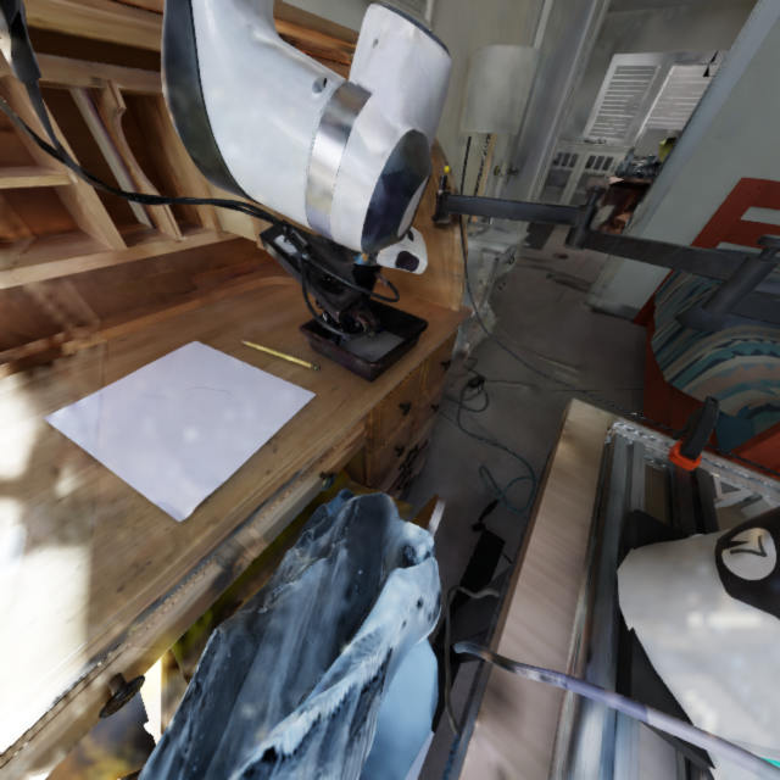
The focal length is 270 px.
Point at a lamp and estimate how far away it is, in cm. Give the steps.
Pixel: (485, 113)
Edges: (464, 110), (520, 126)
Apparent size = √((520 − 464)² + (126 − 110)²) = 58 px
Real size ≈ 24.7 cm
Depth = focal length × real size / apparent size = 270 × 24.7 / 58 = 115.0 cm
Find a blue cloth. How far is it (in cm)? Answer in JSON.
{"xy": [315, 659], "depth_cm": 23.1}
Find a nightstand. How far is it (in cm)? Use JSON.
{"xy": [506, 262], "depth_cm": 146.0}
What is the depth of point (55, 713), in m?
0.218
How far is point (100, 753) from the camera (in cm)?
37.2
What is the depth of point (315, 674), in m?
0.224
